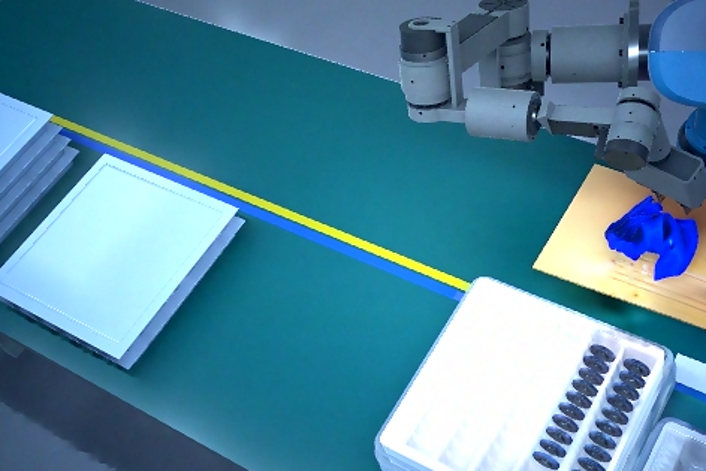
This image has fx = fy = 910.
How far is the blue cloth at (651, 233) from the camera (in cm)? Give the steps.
Actual size: about 14.4 cm
Opposite edges: (625, 214), (690, 262)
Apparent size = sqrt((690 - 625)^2 + (262 - 214)^2) = 81 px
Depth = focal length * actual size / apparent size = 910 * 14.4 / 81 = 161.8 cm
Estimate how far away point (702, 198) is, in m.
1.392
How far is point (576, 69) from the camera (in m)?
1.476
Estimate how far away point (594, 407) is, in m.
1.329
